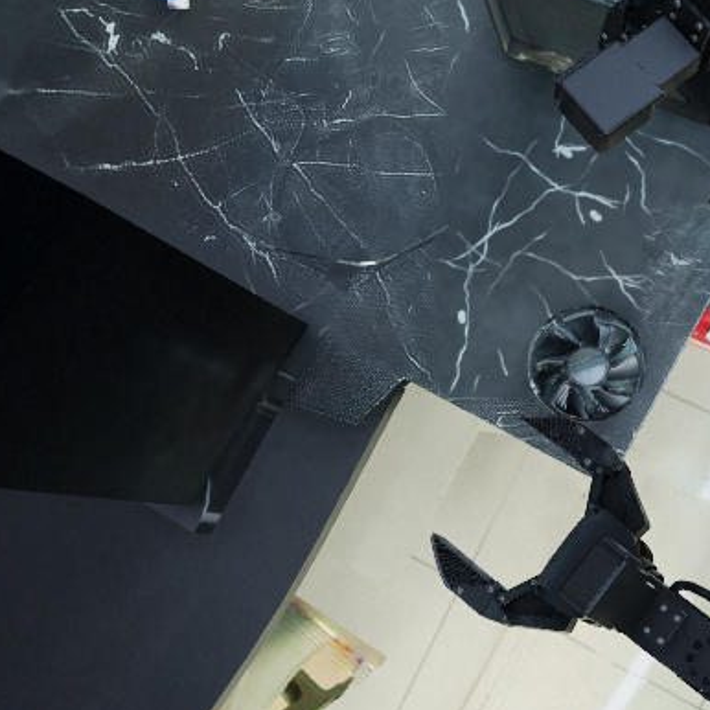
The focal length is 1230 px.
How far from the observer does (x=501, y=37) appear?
1.10 metres

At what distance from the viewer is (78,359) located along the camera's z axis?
2.751 ft

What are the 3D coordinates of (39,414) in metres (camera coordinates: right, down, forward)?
(-0.209, 0.040, 0.836)

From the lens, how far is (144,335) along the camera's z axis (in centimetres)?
89.6

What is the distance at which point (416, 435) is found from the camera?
149.4 centimetres

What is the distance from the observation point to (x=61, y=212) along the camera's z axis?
0.75 meters

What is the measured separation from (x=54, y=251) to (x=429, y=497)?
2.654 feet

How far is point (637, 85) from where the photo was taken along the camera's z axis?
676mm

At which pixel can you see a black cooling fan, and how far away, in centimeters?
(600, 370), 100.5 centimeters

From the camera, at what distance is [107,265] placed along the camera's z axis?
0.81m

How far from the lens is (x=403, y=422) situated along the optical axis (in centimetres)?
150.1

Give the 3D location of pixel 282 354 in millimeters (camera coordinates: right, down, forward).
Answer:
(-65, 0, 1127)
